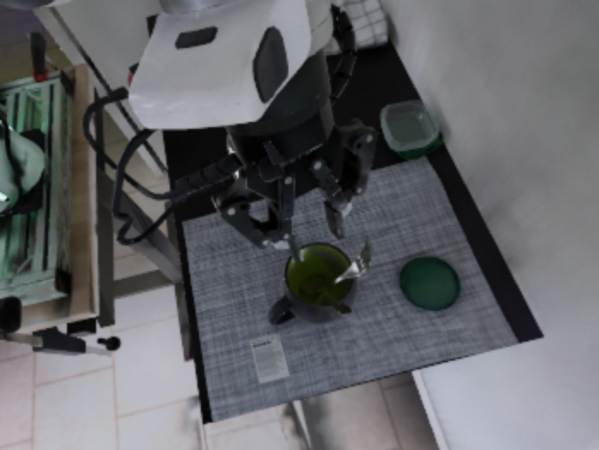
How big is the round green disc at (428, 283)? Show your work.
Physical size ~ 8.8 cm
Opposite edges: (400, 283), (459, 283)
Size in pixels = 459 - 400 = 59 px
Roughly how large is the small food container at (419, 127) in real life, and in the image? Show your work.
Physical size ~ 9.7 cm
Opposite edges: (382, 130), (435, 119)
Size in pixels = sqrt((435 - 382)**2 + (130 - 119)**2) = 54 px
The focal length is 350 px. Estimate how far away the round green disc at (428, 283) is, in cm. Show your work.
Depth = focal length * physical size / size in pixels = 350 * 8.8 / 59 = 52.2 cm
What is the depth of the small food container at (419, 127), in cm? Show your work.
Depth = focal length * physical size / size in pixels = 350 * 9.7 / 54 = 62.9 cm
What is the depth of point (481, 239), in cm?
54.8
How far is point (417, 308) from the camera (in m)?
0.519
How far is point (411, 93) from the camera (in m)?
0.664
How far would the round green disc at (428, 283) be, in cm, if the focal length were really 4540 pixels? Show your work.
Depth = focal length * physical size / size in pixels = 4540 * 8.8 / 59 = 677.2 cm
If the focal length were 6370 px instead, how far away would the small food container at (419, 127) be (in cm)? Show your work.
Depth = focal length * physical size / size in pixels = 6370 * 9.7 / 54 = 1144.2 cm
